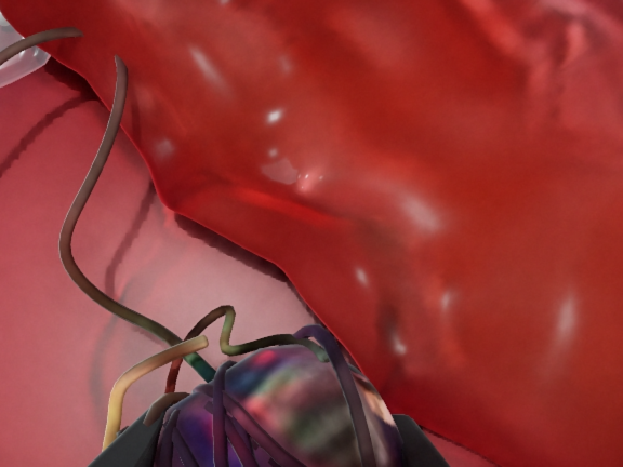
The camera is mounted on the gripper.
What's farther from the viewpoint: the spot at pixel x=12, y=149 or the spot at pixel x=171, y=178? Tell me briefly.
the spot at pixel x=12, y=149
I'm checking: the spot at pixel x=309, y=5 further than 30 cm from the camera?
no
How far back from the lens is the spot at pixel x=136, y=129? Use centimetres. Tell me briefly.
About 14.2 cm.
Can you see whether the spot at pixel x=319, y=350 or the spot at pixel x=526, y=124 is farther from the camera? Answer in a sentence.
The spot at pixel x=526, y=124, it's more distant.
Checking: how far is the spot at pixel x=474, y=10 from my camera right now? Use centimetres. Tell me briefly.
Somewhere near 15.6 cm.
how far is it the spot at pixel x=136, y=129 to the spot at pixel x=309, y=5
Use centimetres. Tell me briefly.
4.4 cm
